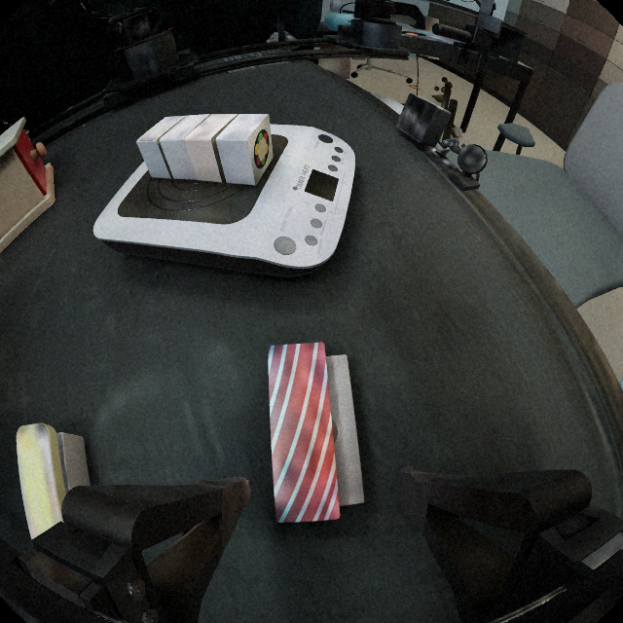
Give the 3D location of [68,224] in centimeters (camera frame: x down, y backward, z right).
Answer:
(-9.3, -22.5, -25.9)

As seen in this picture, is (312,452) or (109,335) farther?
(109,335)

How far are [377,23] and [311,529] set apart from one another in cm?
81.6

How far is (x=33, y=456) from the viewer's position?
96mm

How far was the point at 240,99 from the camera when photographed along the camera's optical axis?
0.337 metres

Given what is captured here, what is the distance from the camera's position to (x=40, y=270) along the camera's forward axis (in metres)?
0.198

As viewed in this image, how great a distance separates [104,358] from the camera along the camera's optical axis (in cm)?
16.0

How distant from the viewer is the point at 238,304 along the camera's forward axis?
179 mm

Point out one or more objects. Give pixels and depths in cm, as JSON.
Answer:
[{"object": "white sushi slice", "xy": [206, 142], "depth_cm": 15.1}, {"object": "white sushi roll", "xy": [244, 134], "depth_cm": 14.8}, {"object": "white stove", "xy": [310, 182], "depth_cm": 18.7}]

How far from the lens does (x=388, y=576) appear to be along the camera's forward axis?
0.104 meters

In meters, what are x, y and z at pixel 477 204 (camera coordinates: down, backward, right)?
(-0.100, -0.230, 0.156)

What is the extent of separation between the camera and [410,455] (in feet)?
0.448

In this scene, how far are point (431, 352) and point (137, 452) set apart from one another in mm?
184

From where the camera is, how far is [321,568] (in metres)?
0.108

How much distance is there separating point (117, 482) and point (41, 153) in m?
0.405

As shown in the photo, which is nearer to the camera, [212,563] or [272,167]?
[212,563]

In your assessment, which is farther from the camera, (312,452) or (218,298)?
(218,298)

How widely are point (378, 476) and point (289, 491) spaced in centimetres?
5.5
